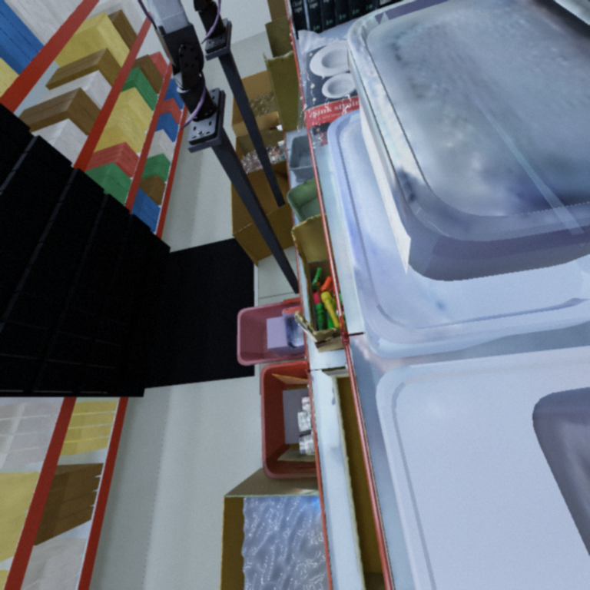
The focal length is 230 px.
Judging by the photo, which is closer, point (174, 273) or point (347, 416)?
point (347, 416)

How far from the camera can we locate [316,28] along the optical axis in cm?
61.1

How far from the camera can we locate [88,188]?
130.9cm

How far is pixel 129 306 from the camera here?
56.56 inches

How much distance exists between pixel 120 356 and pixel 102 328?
18.9 cm

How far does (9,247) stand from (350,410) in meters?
1.437

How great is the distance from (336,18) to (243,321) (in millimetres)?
1156

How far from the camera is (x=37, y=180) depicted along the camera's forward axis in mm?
1075

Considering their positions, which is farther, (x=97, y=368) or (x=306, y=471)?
(x=97, y=368)

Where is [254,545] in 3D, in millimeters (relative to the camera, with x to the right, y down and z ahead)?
(-137, 853, 782)

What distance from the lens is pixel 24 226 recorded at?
3.287 ft

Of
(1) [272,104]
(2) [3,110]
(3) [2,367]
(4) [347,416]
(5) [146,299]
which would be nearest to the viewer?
(4) [347,416]

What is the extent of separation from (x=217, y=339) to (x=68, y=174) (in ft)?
3.978

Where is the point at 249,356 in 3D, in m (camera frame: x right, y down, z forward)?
(-0.242, 0.327, 1.215)

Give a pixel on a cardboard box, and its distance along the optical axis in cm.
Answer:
(331, 339), 40.9 cm

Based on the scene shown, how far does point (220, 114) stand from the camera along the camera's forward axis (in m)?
0.561

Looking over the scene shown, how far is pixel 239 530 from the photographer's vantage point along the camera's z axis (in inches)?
34.80

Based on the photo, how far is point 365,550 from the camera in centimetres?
42.9
